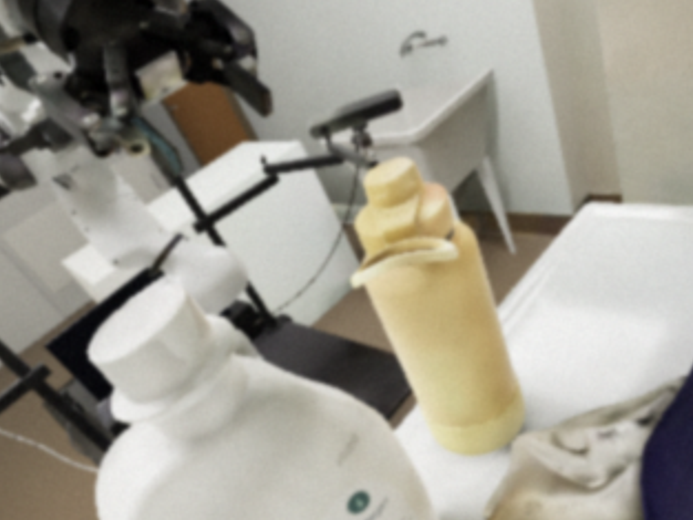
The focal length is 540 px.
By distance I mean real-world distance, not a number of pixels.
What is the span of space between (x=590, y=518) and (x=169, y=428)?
0.878ft

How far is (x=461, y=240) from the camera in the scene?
0.38m

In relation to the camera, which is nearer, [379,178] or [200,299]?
[379,178]

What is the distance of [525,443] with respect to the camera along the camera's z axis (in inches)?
16.27

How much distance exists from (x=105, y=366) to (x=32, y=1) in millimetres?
284

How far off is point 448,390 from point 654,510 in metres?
0.16

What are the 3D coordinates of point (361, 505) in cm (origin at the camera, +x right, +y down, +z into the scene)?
(0.9, 14.4, 29.5)

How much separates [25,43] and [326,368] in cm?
98.2

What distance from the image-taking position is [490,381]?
1.382ft

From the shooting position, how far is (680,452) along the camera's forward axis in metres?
0.31

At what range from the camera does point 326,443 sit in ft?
0.91

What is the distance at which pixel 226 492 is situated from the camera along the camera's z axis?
261 millimetres

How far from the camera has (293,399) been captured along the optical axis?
27.5cm

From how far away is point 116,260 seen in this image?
0.94 metres

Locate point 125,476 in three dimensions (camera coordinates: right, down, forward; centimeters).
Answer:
(-10.8, 10.8, 25.6)

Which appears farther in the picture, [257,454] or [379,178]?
[379,178]

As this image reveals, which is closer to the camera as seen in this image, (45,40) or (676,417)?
(676,417)
